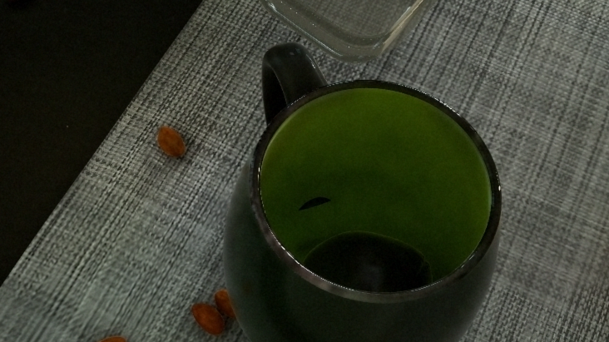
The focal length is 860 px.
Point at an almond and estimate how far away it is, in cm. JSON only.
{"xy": [208, 312], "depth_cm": 37.7}
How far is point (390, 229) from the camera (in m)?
0.391
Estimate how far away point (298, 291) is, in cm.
28.1
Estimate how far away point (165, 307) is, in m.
0.381
